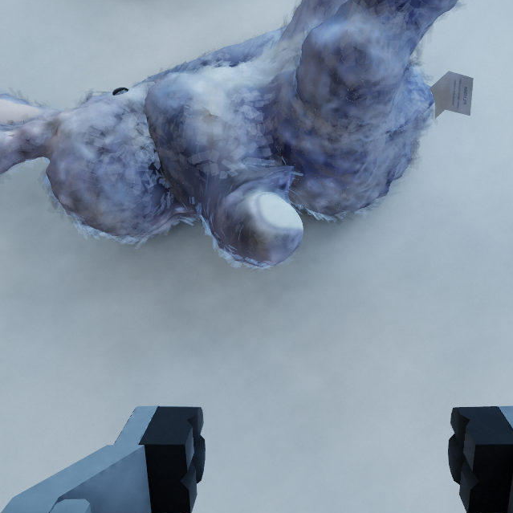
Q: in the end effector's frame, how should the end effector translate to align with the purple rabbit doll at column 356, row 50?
Right by 17 mm, then up by 98 mm.

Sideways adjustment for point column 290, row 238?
Left by 13 mm.

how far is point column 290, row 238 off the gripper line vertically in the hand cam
Up by 17 mm.

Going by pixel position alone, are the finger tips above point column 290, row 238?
No.

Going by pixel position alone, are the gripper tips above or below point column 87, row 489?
Above.

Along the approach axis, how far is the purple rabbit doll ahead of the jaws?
137 mm.

